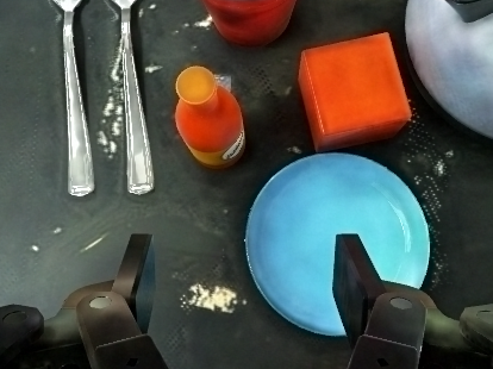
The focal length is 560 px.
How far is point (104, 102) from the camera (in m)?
0.350
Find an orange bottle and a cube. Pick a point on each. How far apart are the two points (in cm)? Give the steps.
Orange bottle: pixel (226, 141), depth ≈ 27.5 cm
Cube: pixel (341, 111), depth ≈ 28.9 cm
Offset in the image plane ≈ 6.1 cm
Depth offset = 28.9 - 27.5 = 1.4 cm
Total distance = √(offset in the image plane² + depth offset²) = √(6.1² + 1.4²) = 6.3 cm
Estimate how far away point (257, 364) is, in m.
0.314
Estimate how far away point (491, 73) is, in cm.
27.4
